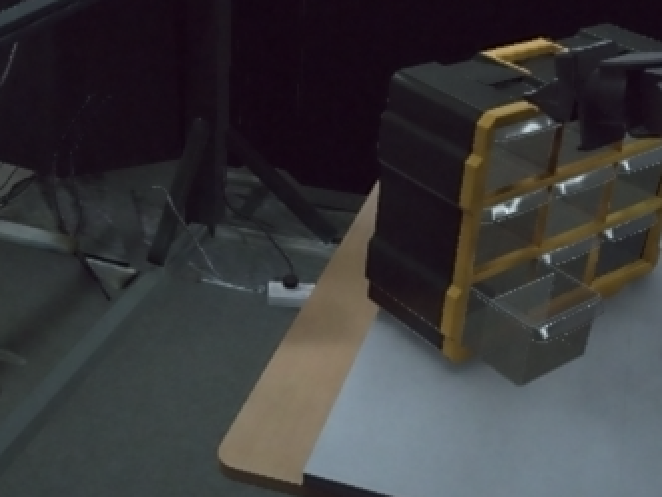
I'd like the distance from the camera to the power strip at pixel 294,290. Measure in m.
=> 2.365
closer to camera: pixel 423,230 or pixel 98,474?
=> pixel 423,230
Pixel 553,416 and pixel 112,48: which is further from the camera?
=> pixel 112,48
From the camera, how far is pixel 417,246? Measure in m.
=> 1.140
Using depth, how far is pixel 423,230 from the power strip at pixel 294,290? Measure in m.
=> 1.261
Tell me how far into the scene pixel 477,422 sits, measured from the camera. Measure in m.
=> 1.091
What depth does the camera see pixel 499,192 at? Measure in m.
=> 1.081
